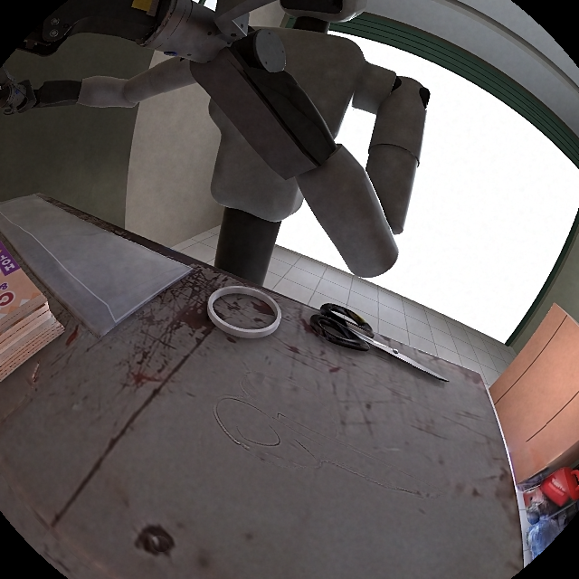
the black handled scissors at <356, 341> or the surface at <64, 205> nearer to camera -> The black handled scissors at <356, 341>
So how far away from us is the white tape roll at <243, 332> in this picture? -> Roughly 25 centimetres
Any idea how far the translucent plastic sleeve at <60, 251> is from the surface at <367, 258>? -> Roughly 41 centimetres
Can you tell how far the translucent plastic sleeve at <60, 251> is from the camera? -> Roughly 22 centimetres
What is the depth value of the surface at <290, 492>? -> Roughly 13 centimetres
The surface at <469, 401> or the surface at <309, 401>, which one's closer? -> The surface at <309, 401>
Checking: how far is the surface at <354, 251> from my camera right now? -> Roughly 33 centimetres
